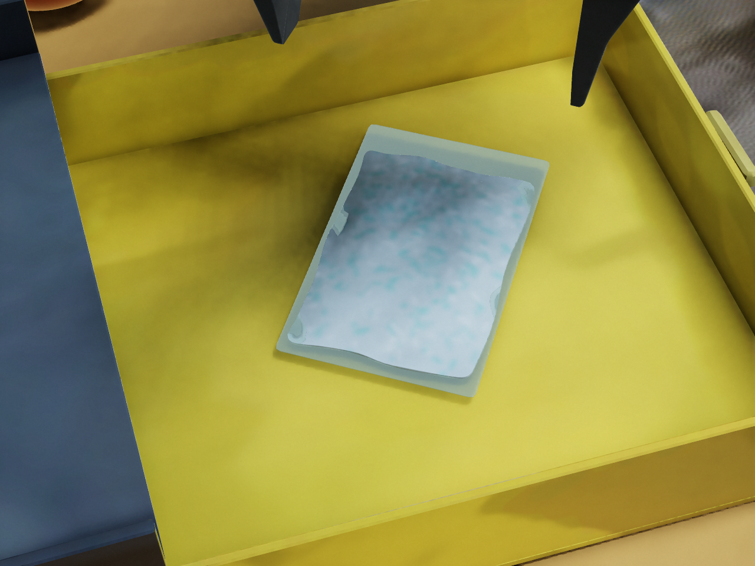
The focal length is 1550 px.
Verify: width of the small plastic package > 3 cm?
Yes.

Camera-to-small plastic package range? Use centimetres.
50.8

